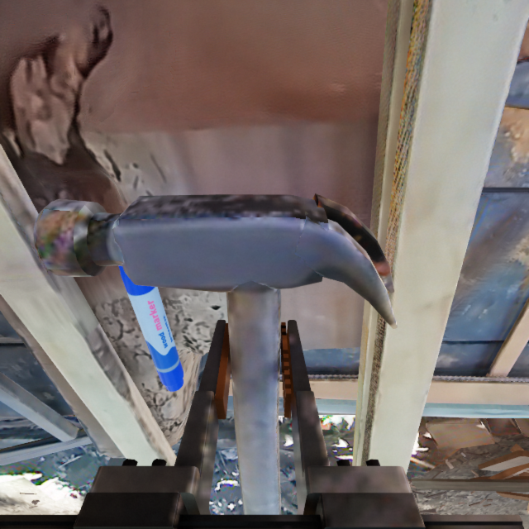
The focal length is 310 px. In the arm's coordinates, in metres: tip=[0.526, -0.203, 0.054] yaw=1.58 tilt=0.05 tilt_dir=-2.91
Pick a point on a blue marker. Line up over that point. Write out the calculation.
Blue marker: pixel (153, 336)
Going straight down, the gripper lands at: (260, 260)
Error right in the picture ≈ -0.075 m
Error up in the picture ≈ -0.053 m
Picture right, in the arm's axes = (cos(yaw), sin(yaw)) = (cos(1.58), sin(1.58)) = (-0.009, 1.000)
Picture up, in the arm's axes = (-sin(yaw), cos(yaw)) = (-1.000, -0.009)
Move = error right × picture right + error up × picture up = -0.075 × (-0.009, 1.000) + (-0.053) × (-1.000, -0.009) = (0.054, -0.075) m
Target = tip + move = (0.526, -0.203) + (0.054, -0.075) = (0.580, -0.278) m
Length of the move = √(0.054² + (-0.075)²) = 0.092 m
Already lined up (within 0.02 m)? 0.092 ≥ 0.02, so no
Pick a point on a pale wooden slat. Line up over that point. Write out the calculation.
Pale wooden slat: pixel (398, 19)
Going straight down, the gripper lands at: (260, 260)
Error right in the picture ≈ 0.056 m
Error up in the picture ≈ 0.123 m
Picture right, in the arm's axes = (cos(yaw), sin(yaw)) = (cos(1.58), sin(1.58)) = (-0.009, 1.000)
Picture up, in the arm's axes = (-sin(yaw), cos(yaw)) = (-1.000, -0.009)
Move = error right × picture right + error up × picture up = 0.056 × (-0.009, 1.000) + 0.123 × (-1.000, -0.009) = (-0.124, 0.055) m
Target = tip + move = (0.526, -0.203) + (-0.124, 0.055) = (0.402, -0.148) m
Length of the move = √((-0.124)² + 0.055²) = 0.136 m
Already lined up (within 0.02 m)? 0.136 ≥ 0.02, so no
